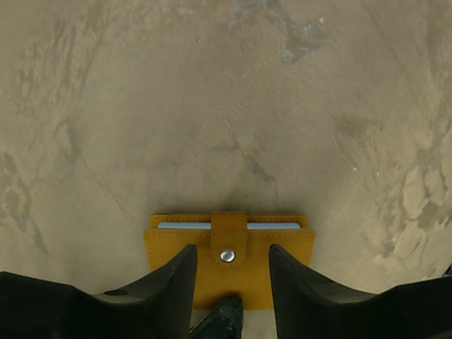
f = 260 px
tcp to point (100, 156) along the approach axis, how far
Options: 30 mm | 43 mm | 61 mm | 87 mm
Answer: 43 mm
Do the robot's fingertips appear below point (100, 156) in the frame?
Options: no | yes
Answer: yes
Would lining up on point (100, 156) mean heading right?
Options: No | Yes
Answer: No
